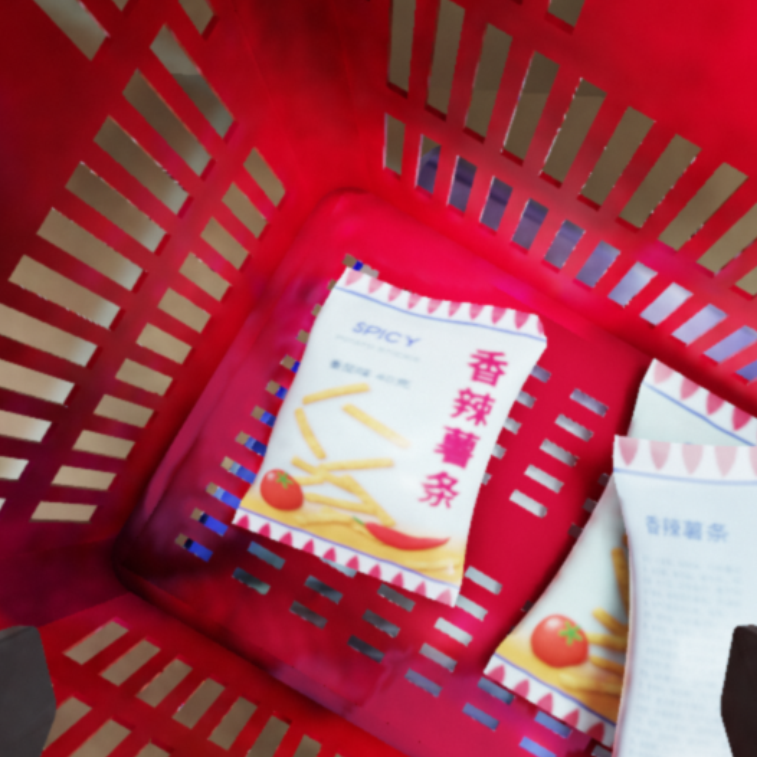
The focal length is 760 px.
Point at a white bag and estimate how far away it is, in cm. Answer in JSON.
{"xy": [405, 456], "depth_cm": 26.0}
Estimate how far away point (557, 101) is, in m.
0.19
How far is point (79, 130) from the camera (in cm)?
17.5
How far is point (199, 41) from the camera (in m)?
0.19
